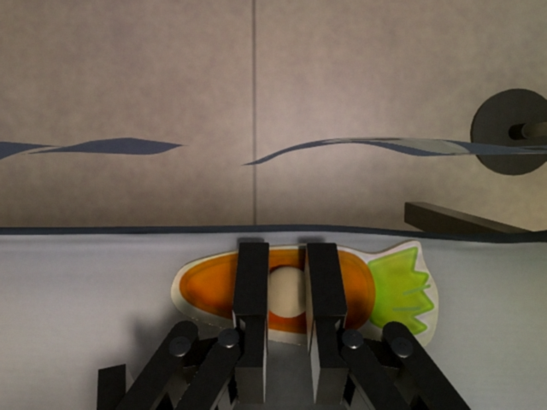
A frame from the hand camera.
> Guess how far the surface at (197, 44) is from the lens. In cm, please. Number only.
84.7
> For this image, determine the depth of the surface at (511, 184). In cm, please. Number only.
87.1
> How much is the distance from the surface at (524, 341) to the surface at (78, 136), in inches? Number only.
34.3
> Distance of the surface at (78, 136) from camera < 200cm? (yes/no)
Yes.
